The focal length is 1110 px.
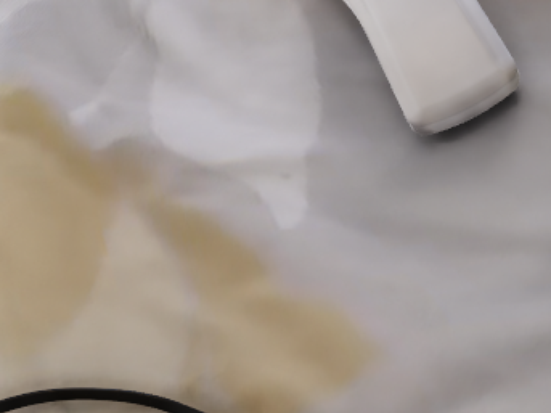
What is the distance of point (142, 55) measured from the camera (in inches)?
21.41

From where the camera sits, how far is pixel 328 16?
20.30 inches

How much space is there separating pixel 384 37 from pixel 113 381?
0.178 meters

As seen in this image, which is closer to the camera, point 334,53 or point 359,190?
point 359,190

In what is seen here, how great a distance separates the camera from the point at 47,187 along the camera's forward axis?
0.510 m

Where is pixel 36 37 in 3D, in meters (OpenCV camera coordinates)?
(-0.123, -0.087, 0.566)

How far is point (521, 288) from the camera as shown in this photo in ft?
1.302

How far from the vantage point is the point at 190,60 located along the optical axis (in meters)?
0.535

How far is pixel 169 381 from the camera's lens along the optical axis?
0.440 metres

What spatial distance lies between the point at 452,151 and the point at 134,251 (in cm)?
14.4

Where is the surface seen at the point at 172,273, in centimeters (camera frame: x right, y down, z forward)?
(-4.4, 2.9, 46.7)

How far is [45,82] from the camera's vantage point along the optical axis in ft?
1.766

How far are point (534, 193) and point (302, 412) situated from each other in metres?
0.120

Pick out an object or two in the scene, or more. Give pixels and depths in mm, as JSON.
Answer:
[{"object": "white remote control", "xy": [415, 40], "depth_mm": 444}]

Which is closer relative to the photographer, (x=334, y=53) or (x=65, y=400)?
(x=65, y=400)

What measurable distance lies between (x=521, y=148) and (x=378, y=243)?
67mm

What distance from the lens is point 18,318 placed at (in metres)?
0.464
